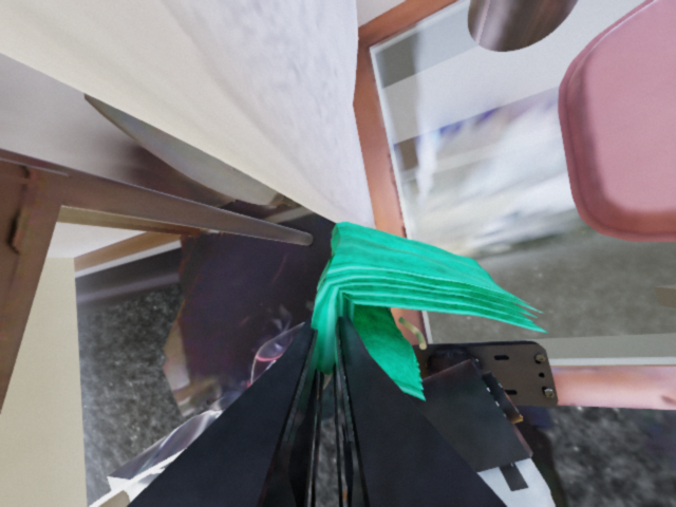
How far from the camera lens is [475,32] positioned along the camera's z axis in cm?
29.0

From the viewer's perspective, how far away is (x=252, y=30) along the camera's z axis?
0.108 meters

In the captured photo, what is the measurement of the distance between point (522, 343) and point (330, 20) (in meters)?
0.369

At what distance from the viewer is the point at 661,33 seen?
0.612 feet

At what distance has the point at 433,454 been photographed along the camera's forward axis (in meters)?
0.035

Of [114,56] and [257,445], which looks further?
[114,56]

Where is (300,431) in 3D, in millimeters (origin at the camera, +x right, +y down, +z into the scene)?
(-12, 59, 72)

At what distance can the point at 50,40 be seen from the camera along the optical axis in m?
0.089

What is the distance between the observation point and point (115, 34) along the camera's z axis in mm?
80

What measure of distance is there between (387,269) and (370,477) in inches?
3.32

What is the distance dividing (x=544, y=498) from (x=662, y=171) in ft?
0.900

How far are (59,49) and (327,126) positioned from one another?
0.501 feet

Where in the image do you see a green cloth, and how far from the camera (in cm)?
(459, 284), 12.3 cm

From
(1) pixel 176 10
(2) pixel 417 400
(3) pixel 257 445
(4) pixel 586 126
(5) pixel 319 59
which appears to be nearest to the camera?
(3) pixel 257 445

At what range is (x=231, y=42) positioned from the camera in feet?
0.330

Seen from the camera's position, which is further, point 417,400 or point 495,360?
point 495,360

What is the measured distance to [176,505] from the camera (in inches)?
1.13

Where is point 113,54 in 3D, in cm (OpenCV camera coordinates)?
(-9.1, -8.0, 8.8)
